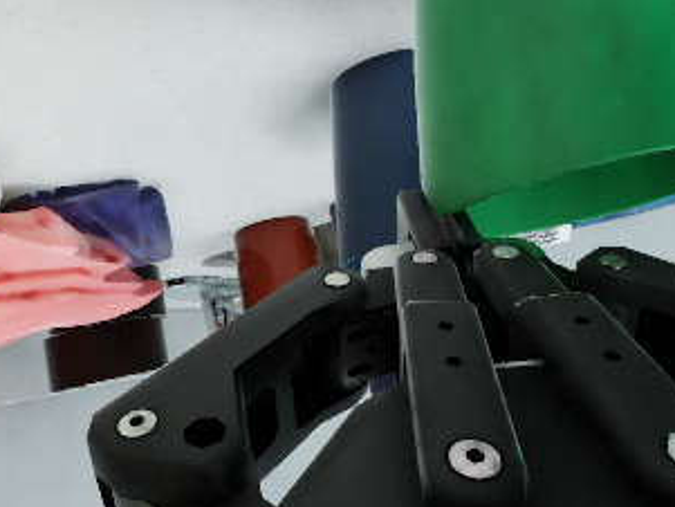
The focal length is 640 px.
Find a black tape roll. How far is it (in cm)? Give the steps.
Location: (140, 342)
Opposite edges: (44, 365), (165, 341)
Apparent size = √((165 − 44)² + (365 − 341)²) = 123 px
Real size ≈ 10.9 cm
Distance = focal length × real size ÷ apparent size = 640 × 10.9 ÷ 123 = 56.7 cm
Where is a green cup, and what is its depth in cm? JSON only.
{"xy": [577, 59], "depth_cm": 12.9}
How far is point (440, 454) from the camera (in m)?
0.07
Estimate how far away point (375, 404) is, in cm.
9.6
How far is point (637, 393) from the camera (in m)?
0.08
